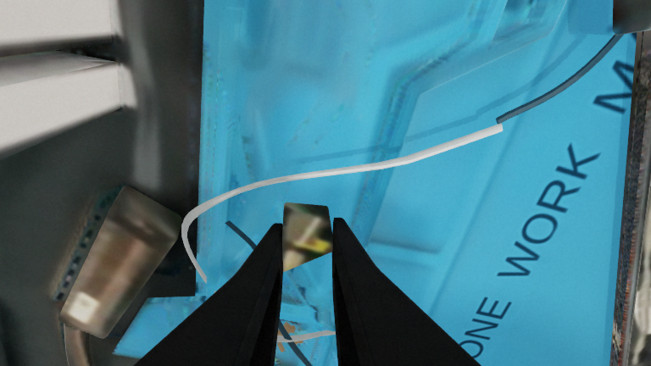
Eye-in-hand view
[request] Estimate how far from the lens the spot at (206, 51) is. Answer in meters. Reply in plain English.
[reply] From the viewpoint of this photo, the spot at (206, 51) is 0.093 m away.
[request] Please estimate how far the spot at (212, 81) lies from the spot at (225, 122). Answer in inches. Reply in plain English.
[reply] The spot at (212, 81) and the spot at (225, 122) sit about 0.5 in from each other.
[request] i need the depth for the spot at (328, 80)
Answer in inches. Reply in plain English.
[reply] In camera coordinates, the spot at (328, 80) has a depth of 3.7 in.
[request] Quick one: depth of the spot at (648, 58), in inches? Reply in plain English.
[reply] The spot at (648, 58) lies at roughly 3.3 in from the camera.
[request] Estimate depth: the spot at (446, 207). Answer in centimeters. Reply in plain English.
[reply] Measured from the camera, the spot at (446, 207) is 11.1 cm away.
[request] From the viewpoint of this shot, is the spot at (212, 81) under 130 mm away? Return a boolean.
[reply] true
